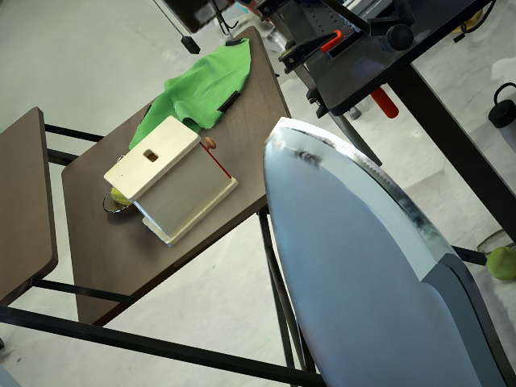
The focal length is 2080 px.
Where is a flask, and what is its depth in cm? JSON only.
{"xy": [504, 109], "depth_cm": 392.4}
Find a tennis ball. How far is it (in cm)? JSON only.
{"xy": [507, 265], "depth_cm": 391.7}
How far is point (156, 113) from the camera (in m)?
3.663
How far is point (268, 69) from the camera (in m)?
3.558
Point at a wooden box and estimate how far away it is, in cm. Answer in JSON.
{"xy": [181, 181], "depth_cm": 326.5}
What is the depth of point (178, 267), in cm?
324.2
